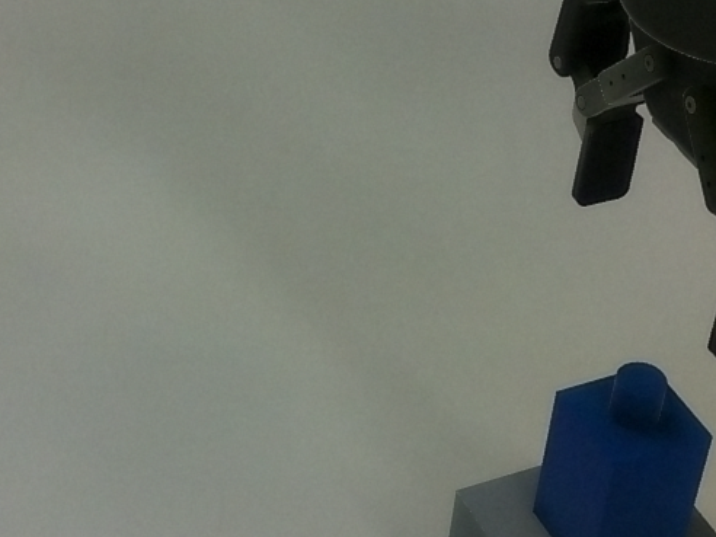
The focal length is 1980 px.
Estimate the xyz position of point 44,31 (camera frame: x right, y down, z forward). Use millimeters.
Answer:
(-196, -149, 1227)

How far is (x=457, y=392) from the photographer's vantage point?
39.55 inches

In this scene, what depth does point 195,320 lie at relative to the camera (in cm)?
103.0

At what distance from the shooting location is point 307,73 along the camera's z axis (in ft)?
3.976

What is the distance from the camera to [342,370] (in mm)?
1010

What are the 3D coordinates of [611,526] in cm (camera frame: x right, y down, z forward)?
(9.9, 10.1, 78.4)

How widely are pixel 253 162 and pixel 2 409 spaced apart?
245 millimetres

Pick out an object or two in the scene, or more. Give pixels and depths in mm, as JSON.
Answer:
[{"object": "blue block", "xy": [641, 483], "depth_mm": 775}]

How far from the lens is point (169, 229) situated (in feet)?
3.564

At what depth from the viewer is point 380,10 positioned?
4.173 feet

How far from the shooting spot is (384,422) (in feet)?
3.226

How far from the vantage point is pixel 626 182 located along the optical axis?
0.763 meters
